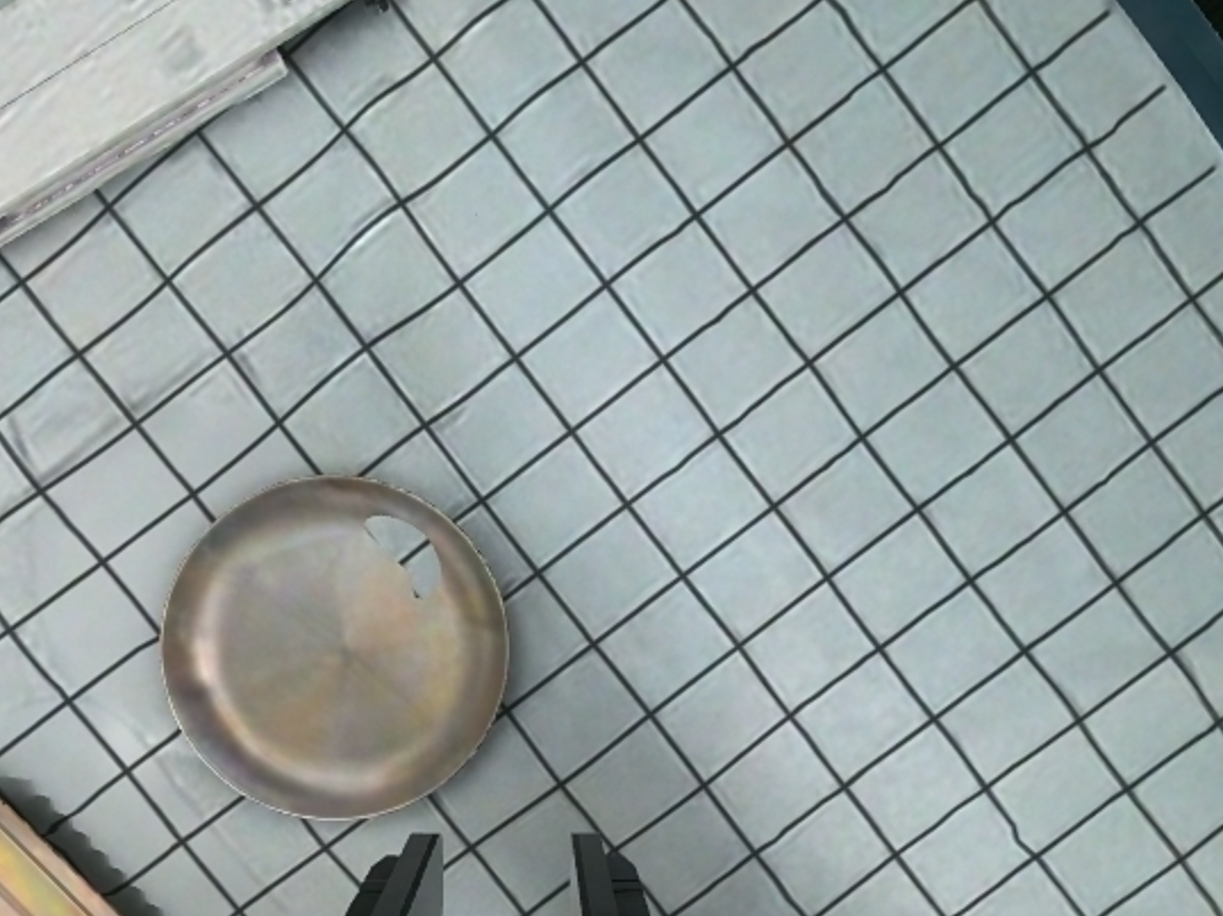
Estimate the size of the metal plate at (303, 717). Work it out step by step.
Actual size ≈ 13.9 cm
Opposite edges: (159, 647), (508, 647)
Size in pixels = 508 − 159 = 349 px
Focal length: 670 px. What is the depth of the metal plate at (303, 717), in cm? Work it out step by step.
Distance = focal length × actual size ÷ size in pixels = 670 × 13.9 ÷ 349 = 26.7 cm
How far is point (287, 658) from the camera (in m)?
0.27
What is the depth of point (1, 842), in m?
0.28
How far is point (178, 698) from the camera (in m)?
0.27
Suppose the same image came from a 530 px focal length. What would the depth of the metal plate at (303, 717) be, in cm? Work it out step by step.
Distance = focal length × actual size ÷ size in pixels = 530 × 13.9 ÷ 349 = 21.1 cm
